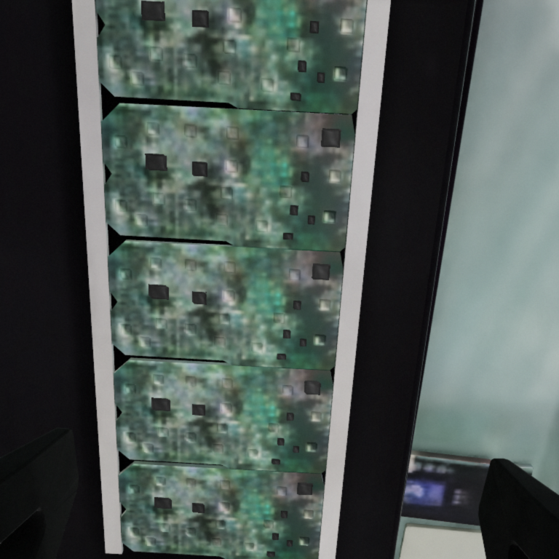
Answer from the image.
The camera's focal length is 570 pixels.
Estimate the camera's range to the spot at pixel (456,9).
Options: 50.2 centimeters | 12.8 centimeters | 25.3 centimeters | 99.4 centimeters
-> 12.8 centimeters
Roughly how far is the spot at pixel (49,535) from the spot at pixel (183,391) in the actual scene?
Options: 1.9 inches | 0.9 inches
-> 1.9 inches
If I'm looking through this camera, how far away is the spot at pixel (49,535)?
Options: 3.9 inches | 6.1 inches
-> 3.9 inches
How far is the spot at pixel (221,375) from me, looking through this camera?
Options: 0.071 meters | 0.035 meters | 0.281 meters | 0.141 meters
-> 0.141 meters
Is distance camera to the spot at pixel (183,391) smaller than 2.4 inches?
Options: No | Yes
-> No
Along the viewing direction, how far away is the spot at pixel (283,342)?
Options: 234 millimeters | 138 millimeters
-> 138 millimeters
